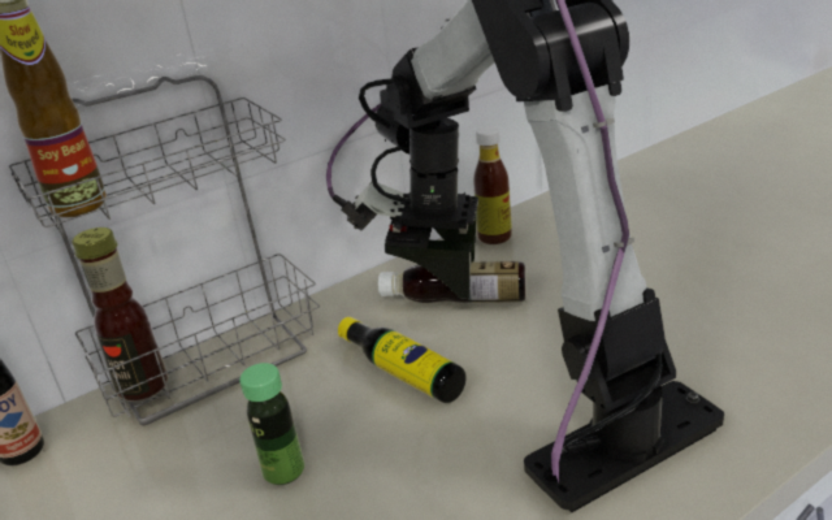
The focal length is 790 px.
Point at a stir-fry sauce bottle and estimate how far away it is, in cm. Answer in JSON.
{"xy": [445, 382], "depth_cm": 83.8}
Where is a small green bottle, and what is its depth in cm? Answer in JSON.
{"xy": [273, 453], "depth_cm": 75.7}
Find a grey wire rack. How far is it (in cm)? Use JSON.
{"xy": [172, 410], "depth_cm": 89.2}
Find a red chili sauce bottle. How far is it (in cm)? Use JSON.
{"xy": [112, 330], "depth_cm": 84.3}
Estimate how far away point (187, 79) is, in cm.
87.2
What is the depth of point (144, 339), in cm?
86.7
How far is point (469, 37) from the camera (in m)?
0.735
